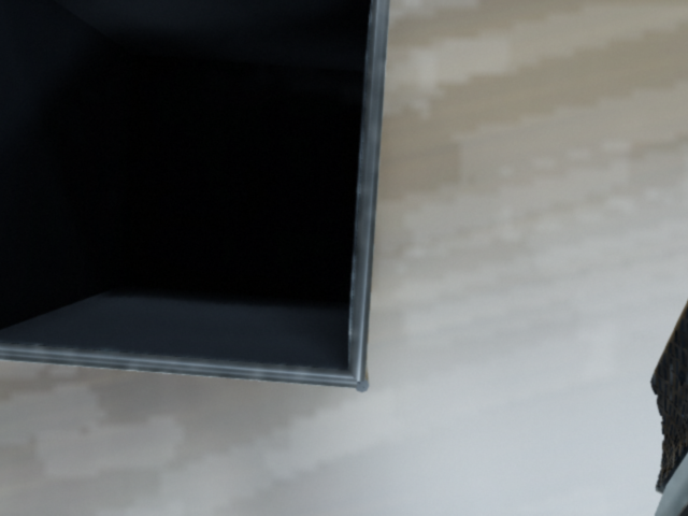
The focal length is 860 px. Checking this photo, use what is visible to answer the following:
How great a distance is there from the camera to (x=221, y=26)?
0.227 m

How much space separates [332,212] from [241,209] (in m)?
0.031

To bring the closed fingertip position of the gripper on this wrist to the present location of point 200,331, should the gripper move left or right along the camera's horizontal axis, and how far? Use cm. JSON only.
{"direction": "left", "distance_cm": 3.1}

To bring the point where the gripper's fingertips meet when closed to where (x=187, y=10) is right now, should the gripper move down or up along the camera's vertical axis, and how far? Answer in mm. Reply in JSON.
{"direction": "up", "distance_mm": 40}

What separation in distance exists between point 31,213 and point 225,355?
0.063 meters

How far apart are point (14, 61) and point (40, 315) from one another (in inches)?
2.47

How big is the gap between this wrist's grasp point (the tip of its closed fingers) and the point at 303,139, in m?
0.159

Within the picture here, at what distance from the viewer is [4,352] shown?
6.86 inches

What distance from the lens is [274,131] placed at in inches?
11.31

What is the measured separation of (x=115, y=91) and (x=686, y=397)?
20.2 centimetres

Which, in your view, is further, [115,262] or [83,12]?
[115,262]

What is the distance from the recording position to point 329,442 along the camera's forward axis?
0.297 meters

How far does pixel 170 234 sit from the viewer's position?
29.0 centimetres

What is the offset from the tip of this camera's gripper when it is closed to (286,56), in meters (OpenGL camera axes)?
(-0.015, 0.042, -0.137)

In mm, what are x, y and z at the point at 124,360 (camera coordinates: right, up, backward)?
(-44, -21, -174)

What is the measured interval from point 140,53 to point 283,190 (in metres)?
0.065

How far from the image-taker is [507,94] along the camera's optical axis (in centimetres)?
28.9

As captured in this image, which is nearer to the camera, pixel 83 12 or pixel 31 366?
pixel 83 12

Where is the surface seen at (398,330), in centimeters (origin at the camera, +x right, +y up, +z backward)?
(1.9, -2.5, -29.5)

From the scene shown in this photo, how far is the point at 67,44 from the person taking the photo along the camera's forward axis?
221 mm

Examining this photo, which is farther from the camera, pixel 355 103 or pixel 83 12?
pixel 355 103

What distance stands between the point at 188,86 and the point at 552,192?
0.127 metres

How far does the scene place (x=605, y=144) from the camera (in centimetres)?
29.0

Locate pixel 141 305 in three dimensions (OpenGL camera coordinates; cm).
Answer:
(-5.8, -1.4, -24.5)

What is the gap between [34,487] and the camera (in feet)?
0.982
